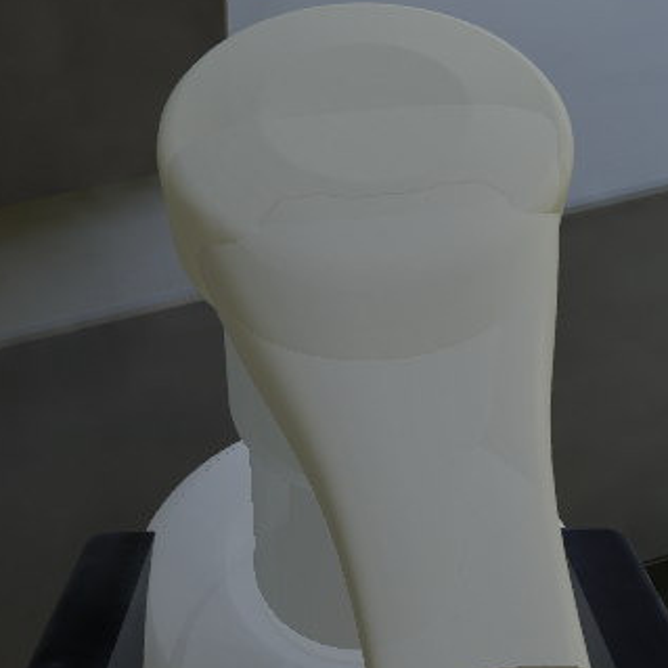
If I drew a straight line from pixel (631, 532) to pixel (82, 1), how long would it be? (Unit: cm) Answer in JSON. Answer: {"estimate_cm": 15.0}
Estimate the distance between the camera and pixel (82, 1). (Unit: cm) Answer in JSON. Answer: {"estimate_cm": 19.7}
Find the depth of pixel (189, 294). (Unit: cm) Answer in JSON. Answer: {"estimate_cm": 20.9}
How far apart are pixel (88, 275) and pixel (76, 126) in real space, point to point? (Unit: cm) Answer in JSON. Answer: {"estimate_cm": 2.0}
Straight-line distance, pixel (76, 380) to pixel (189, 294)? (Unit: cm) Answer in JSON. Answer: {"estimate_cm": 1.9}
which is deeper pixel (631, 532) or pixel (76, 380)
Answer in JSON. Answer: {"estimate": "pixel (631, 532)"}
